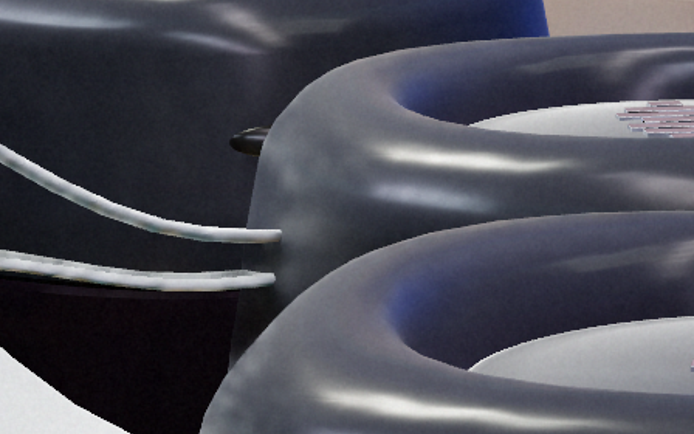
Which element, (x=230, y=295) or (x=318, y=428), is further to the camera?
(x=230, y=295)

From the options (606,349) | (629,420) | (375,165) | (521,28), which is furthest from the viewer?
(521,28)

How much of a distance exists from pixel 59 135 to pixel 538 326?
0.679ft

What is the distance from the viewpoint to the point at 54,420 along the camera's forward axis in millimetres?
385

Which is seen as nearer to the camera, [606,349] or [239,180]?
[606,349]

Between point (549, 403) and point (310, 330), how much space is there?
34 mm

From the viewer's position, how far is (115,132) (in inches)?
22.78

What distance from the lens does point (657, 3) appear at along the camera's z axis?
1825 millimetres

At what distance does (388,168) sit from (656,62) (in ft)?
0.261

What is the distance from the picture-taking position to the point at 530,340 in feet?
1.259

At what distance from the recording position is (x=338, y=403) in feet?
1.081

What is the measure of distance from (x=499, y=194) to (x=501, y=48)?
0.078 metres

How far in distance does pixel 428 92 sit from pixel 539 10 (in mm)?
133

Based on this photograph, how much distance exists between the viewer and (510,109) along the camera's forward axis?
1.662 ft

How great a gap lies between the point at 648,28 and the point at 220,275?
1372 millimetres

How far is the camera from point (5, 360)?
1.274 ft

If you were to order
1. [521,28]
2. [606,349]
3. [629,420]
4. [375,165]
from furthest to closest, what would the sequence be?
[521,28], [375,165], [606,349], [629,420]

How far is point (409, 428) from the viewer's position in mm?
323

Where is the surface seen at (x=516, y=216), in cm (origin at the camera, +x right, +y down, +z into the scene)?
(1.8, 0.0, 43.3)

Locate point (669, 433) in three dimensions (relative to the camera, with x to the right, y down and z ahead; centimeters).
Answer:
(2.5, 1.7, 31.6)

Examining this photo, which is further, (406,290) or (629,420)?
(406,290)

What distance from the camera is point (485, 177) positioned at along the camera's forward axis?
17.20 inches

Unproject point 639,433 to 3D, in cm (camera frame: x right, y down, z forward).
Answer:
(2.3, 1.7, 31.7)
